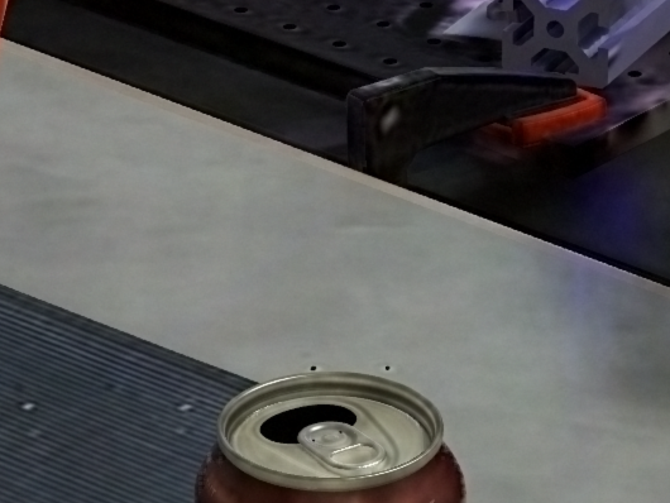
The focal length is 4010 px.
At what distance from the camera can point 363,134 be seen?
4.569 feet

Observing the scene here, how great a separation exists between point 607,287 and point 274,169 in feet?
0.47

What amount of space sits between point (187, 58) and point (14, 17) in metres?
0.08

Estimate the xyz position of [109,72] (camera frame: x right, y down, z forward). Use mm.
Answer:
(-85, -67, 1512)

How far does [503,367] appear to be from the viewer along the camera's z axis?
1253 mm

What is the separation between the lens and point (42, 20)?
1.56m

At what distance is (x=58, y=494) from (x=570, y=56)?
36.1 cm

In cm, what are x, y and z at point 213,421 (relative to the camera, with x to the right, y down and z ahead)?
(-3.7, 5.2, 121.6)

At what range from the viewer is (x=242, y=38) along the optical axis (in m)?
1.52

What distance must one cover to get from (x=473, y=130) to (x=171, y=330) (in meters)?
0.21

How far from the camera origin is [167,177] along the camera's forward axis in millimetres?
1379

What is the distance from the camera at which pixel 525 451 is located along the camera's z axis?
1204 mm

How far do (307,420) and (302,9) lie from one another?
21.69 inches

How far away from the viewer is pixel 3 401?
122.8 cm

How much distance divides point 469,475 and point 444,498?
23.5cm

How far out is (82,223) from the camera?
1.35 metres

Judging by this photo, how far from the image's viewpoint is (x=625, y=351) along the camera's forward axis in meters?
1.26

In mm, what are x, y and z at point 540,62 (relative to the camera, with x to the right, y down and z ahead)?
(75, -69, 1474)
